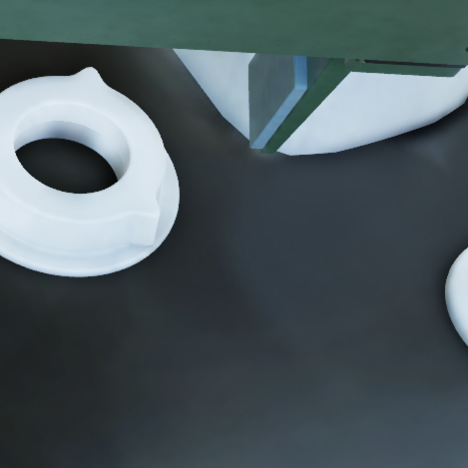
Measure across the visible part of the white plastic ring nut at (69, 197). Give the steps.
Real size ≈ 6.0 cm
Opposite edges: (13, 84), (107, 273)
Size in pixels = √((107 − 13)² + (273 − 84)²) = 211 px
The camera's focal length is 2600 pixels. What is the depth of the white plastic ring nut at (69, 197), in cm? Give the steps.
Distance = focal length × real size ÷ size in pixels = 2600 × 6.0 ÷ 211 = 73.9 cm
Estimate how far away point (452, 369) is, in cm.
71.2
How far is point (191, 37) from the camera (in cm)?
55.0
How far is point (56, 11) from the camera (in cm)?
53.6
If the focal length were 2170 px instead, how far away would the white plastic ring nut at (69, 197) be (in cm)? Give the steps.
Distance = focal length × real size ÷ size in pixels = 2170 × 6.0 ÷ 211 = 61.7 cm
